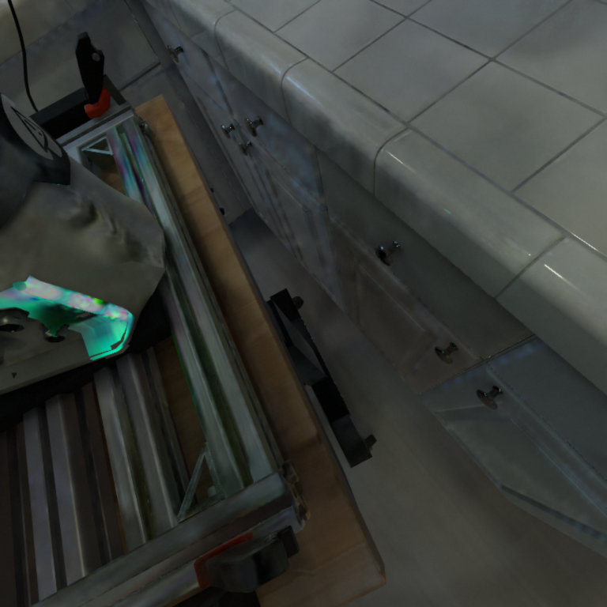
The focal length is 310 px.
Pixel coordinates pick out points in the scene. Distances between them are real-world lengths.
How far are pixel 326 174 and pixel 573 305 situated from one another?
1.065 ft

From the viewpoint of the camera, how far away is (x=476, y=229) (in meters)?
0.238

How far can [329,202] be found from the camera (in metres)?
0.491

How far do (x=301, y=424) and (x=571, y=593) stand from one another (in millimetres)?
1125

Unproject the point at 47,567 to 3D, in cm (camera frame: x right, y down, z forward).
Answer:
(-18.0, 18.6, 21.7)

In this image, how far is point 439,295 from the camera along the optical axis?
1.255ft

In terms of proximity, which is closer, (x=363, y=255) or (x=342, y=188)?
(x=342, y=188)

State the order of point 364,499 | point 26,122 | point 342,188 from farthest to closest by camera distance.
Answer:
point 364,499 → point 342,188 → point 26,122

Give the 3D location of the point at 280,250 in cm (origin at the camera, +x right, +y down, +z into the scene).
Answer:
(-10.3, -23.5, 136.4)

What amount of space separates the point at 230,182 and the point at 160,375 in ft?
3.456

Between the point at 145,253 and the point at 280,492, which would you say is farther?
the point at 145,253

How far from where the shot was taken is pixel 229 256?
0.324 metres

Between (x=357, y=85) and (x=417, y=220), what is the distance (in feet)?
0.501

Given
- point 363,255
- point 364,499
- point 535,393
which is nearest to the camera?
point 535,393

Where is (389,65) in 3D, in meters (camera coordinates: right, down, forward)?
(0.087, -0.241, 0.313)

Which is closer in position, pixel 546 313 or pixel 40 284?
pixel 40 284

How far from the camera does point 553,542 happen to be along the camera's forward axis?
85.9 cm

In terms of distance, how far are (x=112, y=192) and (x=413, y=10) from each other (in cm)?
36.6

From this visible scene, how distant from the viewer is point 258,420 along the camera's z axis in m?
0.247

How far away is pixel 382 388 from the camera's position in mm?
1083

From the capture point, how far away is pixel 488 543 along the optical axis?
0.885 m

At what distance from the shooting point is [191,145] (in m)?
0.988

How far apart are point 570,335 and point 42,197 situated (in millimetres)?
359
